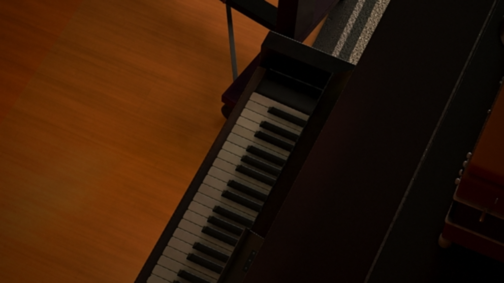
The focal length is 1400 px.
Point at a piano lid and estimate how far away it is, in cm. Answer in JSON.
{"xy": [320, 234], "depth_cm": 223.3}
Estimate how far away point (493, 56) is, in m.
2.44
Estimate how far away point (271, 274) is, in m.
2.19
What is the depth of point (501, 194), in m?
2.06
